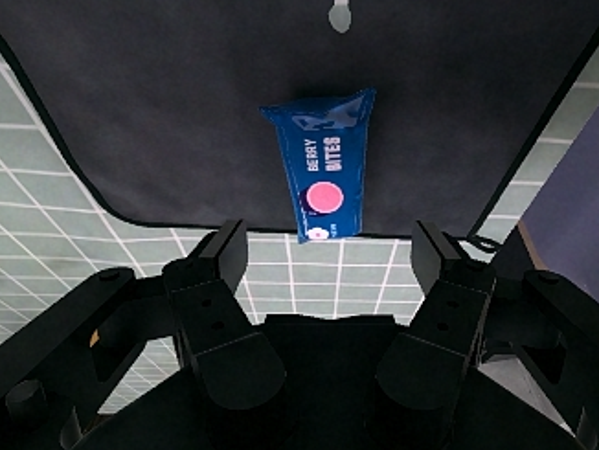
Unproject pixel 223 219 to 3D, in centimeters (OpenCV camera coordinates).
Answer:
(-5.8, -0.6, 28.5)

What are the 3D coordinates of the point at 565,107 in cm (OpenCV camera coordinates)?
(15.2, -6.8, 18.4)

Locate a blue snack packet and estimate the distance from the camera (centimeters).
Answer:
(320,158), 18.5 centimeters

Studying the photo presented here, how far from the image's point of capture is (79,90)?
0.200 metres

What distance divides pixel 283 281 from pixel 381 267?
0.100 m

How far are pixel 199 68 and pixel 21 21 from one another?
0.080m

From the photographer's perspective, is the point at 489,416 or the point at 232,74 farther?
the point at 232,74

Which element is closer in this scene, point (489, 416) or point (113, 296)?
point (489, 416)

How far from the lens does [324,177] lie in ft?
0.635

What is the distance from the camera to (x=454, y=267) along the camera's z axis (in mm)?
103

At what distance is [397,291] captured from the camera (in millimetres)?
371

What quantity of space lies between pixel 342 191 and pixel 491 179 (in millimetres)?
111

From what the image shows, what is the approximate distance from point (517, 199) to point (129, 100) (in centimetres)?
26.5

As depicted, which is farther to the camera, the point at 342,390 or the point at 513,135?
the point at 513,135

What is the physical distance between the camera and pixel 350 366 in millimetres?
71

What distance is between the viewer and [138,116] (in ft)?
0.693

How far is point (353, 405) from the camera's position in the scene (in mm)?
63

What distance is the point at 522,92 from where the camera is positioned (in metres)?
0.176
